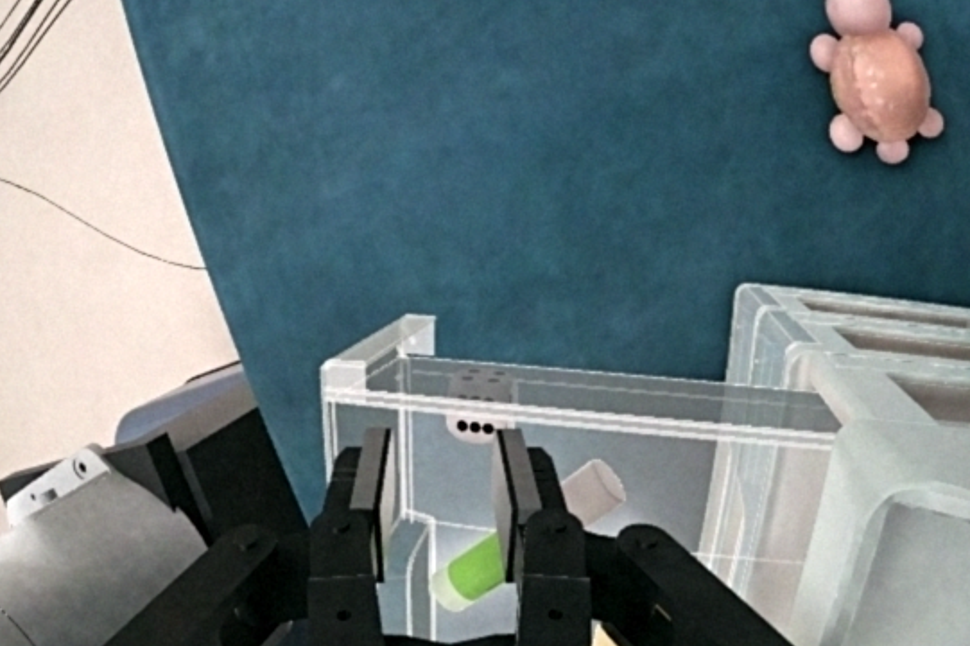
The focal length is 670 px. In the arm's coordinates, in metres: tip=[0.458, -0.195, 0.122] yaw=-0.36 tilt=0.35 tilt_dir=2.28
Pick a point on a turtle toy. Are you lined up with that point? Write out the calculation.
Turtle toy: pixel (893, 113)
Spot straight below the gripper: (478, 423)
Offset right in the picture ≈ 0.156 m
Offset up in the picture ≈ 0.115 m
Picture right, in the arm's axes = (cos(yaw), sin(yaw)) = (cos(-0.36), sin(-0.36)) = (0.936, -0.352)
Picture up, in the arm's axes = (-sin(yaw), cos(yaw)) = (0.352, 0.936)
Move = offset right * picture right + offset up * picture up = 0.156 * (0.936, -0.352) + 0.115 * (0.352, 0.936) = (0.186, 0.053) m
Target = tip + move = (0.458, -0.195) + (0.186, 0.053) = (0.644, -0.142) m
Distance to move = sqrt(0.186^2 + 0.053^2) = 0.193 m
Lined up (within 0.02 m)? 0.193 >= 0.02, so no
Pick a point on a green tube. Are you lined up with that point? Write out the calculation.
Green tube: pixel (481, 558)
Spot straight below the gripper: (478, 423)
Offset right in the picture ≈ 0.006 m
Offset up in the picture ≈ -0.041 m
Picture right, in the arm's axes = (cos(yaw), sin(yaw)) = (cos(-0.36), sin(-0.36)) = (0.936, -0.352)
Picture up, in the arm's axes = (-sin(yaw), cos(yaw)) = (0.352, 0.936)
Move = offset right * picture right + offset up * picture up = 0.006 * (0.936, -0.352) + (-0.041) * (0.352, 0.936) = (-0.009, -0.040) m
Target = tip + move = (0.458, -0.195) + (-0.009, -0.040) = (0.449, -0.235) m
Distance to move = sqrt((-0.009)^2 + (-0.040)^2) = 0.041 m
Lined up (within 0.02 m)? 0.041 >= 0.02, so no
